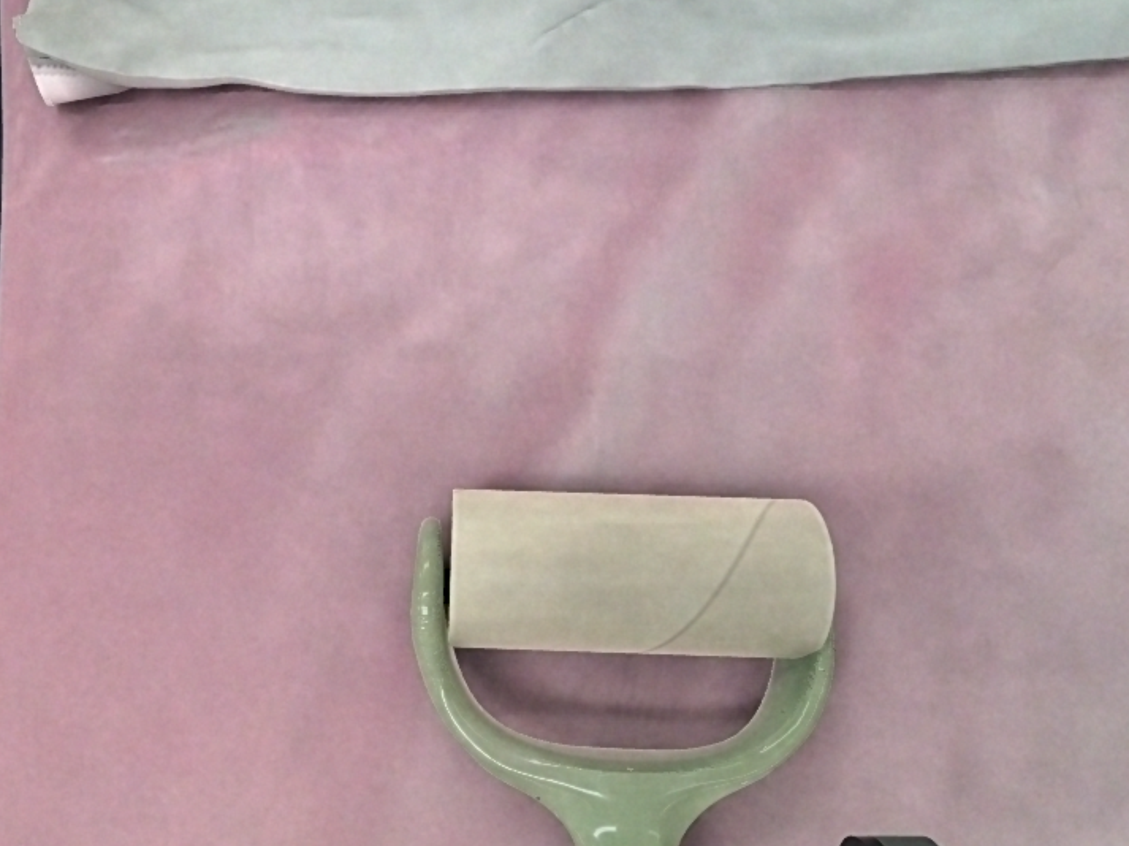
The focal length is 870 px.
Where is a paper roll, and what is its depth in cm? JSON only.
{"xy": [700, 572], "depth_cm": 22.2}
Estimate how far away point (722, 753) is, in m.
0.227
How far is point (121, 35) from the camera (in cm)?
27.1
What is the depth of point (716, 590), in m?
0.222
